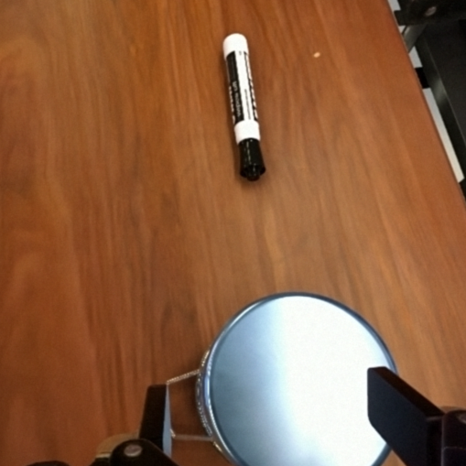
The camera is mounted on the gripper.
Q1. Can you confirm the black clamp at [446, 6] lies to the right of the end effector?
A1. yes

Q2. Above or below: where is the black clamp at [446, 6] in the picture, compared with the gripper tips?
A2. above

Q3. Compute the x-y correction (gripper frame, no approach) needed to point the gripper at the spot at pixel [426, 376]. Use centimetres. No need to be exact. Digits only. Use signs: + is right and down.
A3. +12, +4

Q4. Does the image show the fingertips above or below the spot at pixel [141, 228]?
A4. below

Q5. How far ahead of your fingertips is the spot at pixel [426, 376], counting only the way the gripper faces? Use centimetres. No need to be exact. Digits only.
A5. 9

